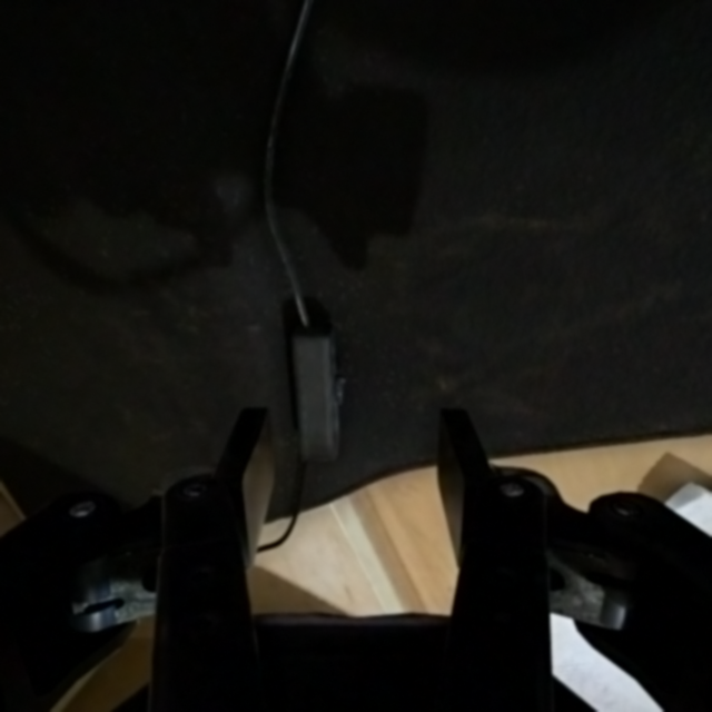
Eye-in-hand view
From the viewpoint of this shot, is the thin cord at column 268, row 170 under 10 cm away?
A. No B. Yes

A

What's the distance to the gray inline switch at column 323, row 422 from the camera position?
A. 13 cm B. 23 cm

B

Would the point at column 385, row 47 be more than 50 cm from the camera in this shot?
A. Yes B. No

B

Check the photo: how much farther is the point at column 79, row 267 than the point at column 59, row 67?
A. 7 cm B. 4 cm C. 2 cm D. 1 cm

B

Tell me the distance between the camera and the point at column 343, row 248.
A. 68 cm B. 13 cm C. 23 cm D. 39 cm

C

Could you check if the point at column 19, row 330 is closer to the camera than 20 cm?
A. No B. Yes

A

